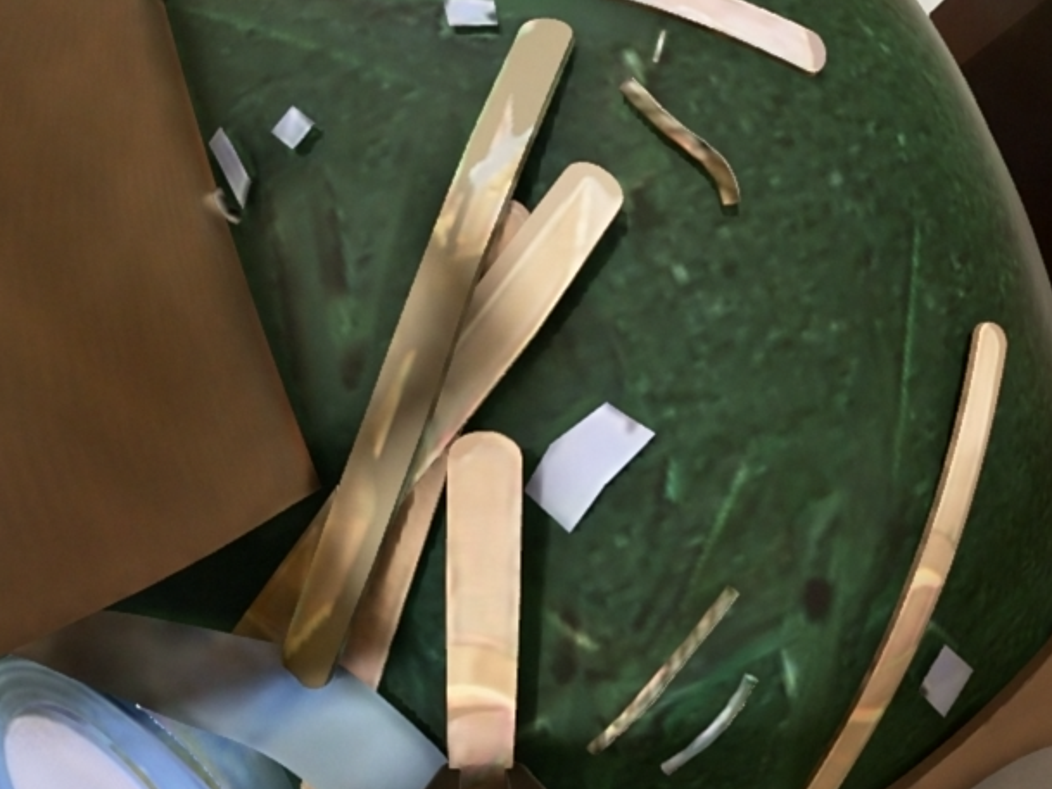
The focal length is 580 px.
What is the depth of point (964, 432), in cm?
7.8
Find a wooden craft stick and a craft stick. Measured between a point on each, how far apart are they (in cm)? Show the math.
Wooden craft stick: at (346, 529), depth ≈ 8.7 cm
Craft stick: at (564, 218), depth ≈ 8.4 cm
Difference in the image plane ≈ 5.8 cm
Depth difference = 8.7 − 8.4 = 0.3 cm
Total distance = √(difference in the image plane² + depth difference²) = √(5.8² + 0.3²) = 5.8 cm
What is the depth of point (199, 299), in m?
0.08
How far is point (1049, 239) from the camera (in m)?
0.23
